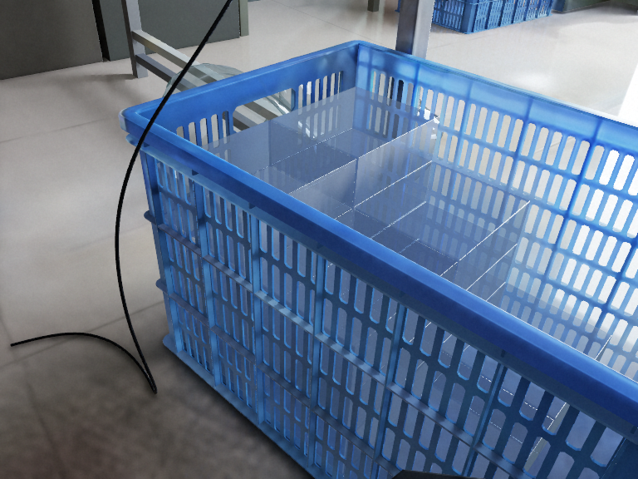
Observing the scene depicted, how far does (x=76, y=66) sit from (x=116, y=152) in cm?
69.2

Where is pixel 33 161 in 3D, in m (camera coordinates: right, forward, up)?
(-0.703, 1.377, 0.191)

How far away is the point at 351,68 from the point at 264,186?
484 mm

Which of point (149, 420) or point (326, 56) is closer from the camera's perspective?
point (149, 420)

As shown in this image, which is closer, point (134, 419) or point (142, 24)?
point (134, 419)

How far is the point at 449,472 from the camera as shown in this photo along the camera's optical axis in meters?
0.541

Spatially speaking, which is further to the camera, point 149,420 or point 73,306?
point 73,306

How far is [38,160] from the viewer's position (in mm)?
1381

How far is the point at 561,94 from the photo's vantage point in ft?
6.190

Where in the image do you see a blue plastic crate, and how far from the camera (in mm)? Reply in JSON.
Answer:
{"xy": [593, 445], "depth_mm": 408}

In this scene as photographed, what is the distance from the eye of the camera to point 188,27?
2.099 metres

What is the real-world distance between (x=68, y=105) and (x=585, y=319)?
1.498m

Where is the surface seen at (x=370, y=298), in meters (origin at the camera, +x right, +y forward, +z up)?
(0.047, 0.515, -0.055)

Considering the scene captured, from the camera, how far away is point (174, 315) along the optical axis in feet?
2.757

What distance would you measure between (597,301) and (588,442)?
479 millimetres

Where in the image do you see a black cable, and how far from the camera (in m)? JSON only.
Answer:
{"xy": [147, 128], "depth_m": 0.583}

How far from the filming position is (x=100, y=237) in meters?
1.135

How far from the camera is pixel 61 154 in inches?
55.64

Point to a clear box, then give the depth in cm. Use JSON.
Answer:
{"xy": [379, 152], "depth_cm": 79.1}

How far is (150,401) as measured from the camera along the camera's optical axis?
0.816m
